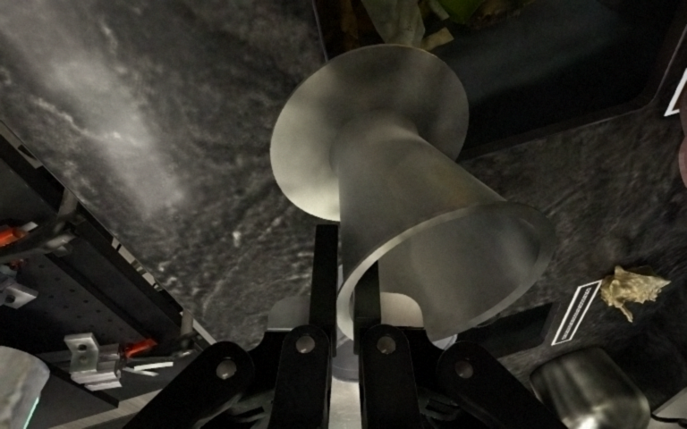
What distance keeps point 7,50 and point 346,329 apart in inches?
8.12

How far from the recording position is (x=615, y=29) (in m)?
0.427

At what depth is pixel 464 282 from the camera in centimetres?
15.2

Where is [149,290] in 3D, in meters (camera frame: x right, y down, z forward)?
(-0.266, 0.105, 0.540)

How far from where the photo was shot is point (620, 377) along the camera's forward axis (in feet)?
2.086

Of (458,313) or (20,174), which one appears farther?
(20,174)

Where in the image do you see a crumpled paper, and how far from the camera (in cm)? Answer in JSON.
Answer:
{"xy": [634, 285], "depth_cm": 47.0}

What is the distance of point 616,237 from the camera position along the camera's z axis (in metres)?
0.435

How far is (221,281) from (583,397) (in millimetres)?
606

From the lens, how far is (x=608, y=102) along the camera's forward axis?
37.0 centimetres

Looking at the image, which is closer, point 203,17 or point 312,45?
point 203,17

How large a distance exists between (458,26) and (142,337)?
23.53 inches

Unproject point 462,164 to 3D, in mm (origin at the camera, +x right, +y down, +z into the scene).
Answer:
(93, -39, 305)

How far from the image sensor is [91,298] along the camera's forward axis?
0.491 metres

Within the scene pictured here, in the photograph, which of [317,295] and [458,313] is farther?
[458,313]

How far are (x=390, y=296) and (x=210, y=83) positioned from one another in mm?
168

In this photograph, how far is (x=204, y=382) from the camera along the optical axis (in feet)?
0.296

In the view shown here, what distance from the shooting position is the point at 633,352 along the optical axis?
71.7 centimetres

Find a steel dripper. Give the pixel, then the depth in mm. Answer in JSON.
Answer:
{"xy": [385, 179], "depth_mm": 124}
